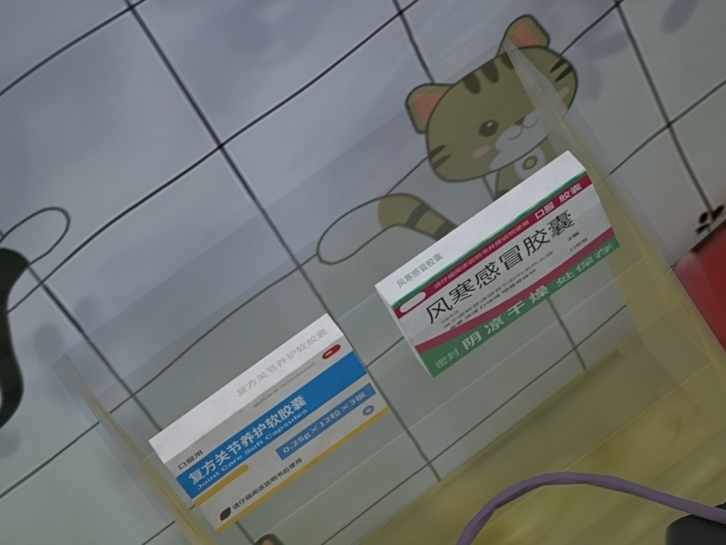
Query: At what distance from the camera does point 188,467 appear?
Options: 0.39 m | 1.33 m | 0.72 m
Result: 1.33 m
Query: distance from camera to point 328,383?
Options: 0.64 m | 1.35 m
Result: 1.35 m
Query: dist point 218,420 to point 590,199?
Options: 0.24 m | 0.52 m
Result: 0.24 m
